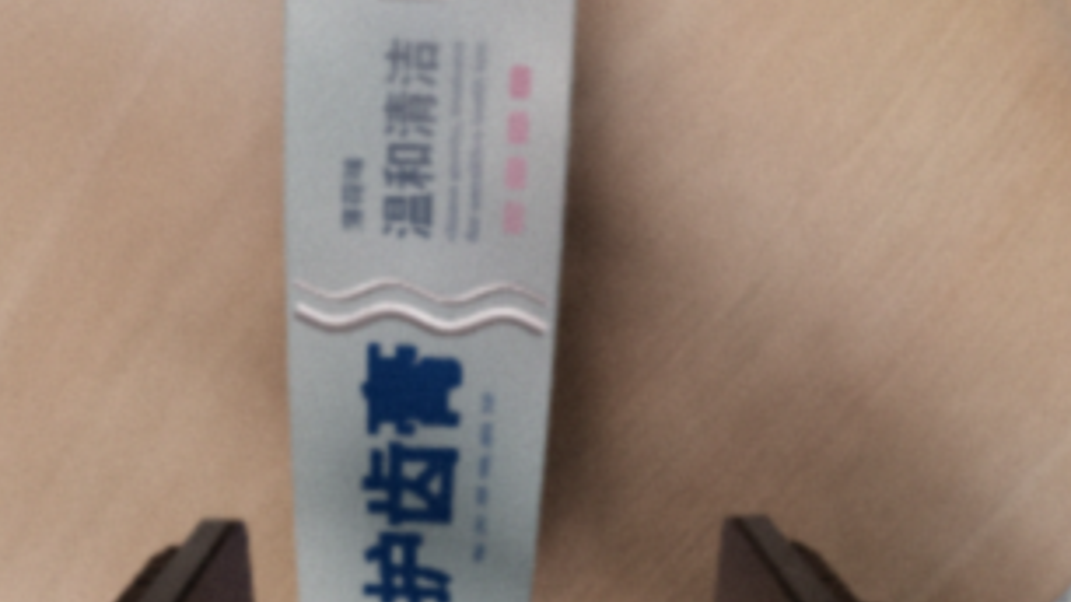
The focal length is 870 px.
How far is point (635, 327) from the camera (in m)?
0.222
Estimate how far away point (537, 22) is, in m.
0.157
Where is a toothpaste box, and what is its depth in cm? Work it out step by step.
Position in the image: (421, 348)
Opposite edges: (284, 163), (566, 170)
Span in pixels = sqrt((566 - 284)^2 + (170 - 163)^2) = 282 px
True span ≈ 5.6 cm
Distance = focal length * true span / span in pixels = 870 * 5.6 / 282 = 17.3 cm
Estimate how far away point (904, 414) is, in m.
0.228
